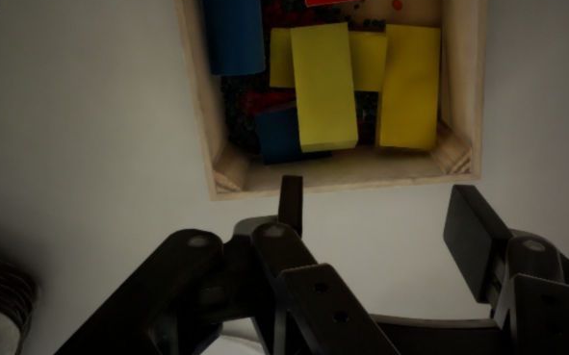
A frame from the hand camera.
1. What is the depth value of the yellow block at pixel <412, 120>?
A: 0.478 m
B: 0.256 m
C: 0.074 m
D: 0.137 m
B
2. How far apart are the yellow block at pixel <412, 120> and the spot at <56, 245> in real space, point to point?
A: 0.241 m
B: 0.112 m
A
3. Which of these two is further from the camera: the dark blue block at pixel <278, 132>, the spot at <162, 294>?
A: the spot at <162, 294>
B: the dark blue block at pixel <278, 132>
B
